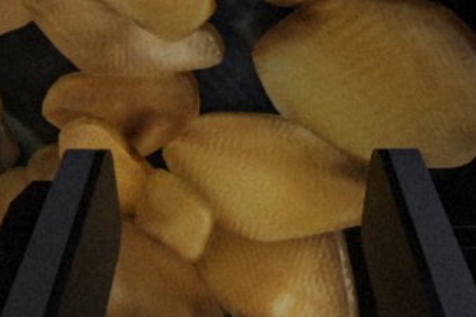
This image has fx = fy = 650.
Operator: Is point (367, 42) leftward or rightward of the gripper?
Robot: right
Operator: what depth is point (367, 42) at
Measure in mm.
Robot: 162 millimeters
